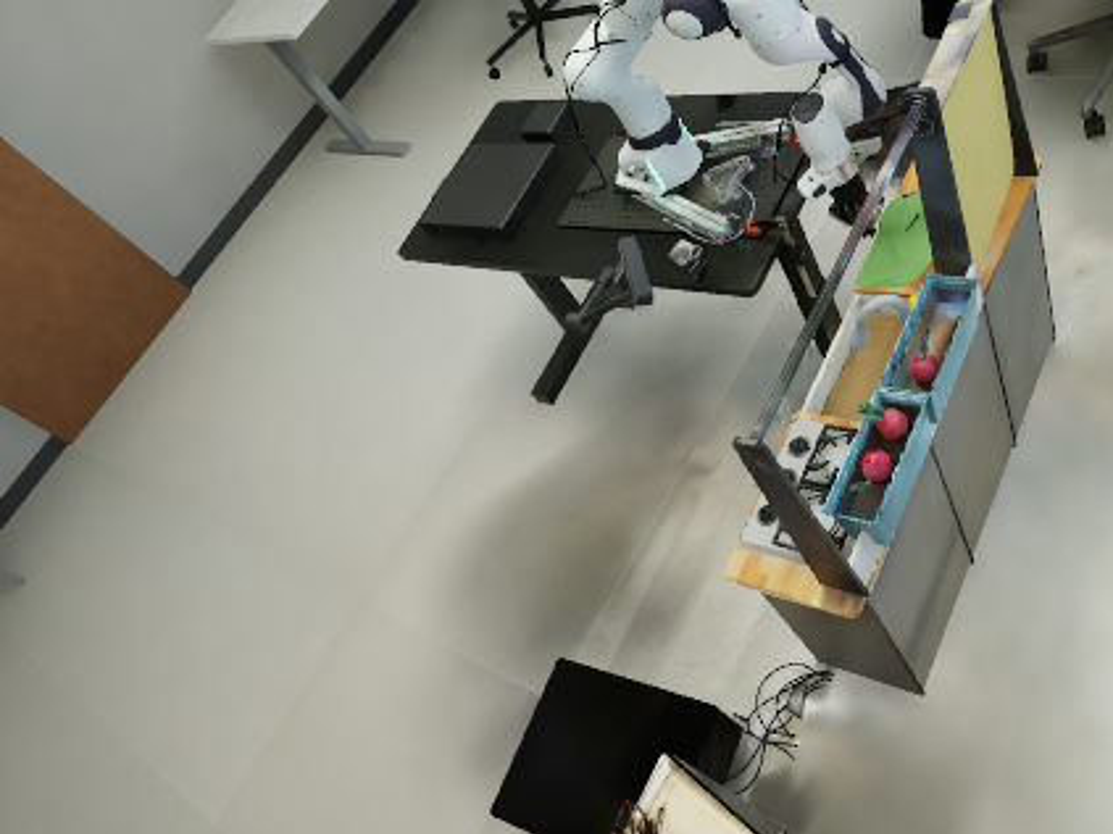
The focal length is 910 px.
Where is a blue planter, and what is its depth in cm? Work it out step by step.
Location: (956, 301)
Edges: (912, 394), (961, 276)
Span in the image = sqrt((961 - 912)^2 + (394 - 276)^2) = 128 px
Physical span: about 23.9 cm
Distance from the camera = focal length * physical span / span in the image = 910 * 23.9 / 128 = 169.9 cm
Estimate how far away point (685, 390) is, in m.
2.863
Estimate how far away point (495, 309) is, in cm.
348.0
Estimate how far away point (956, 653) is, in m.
2.105
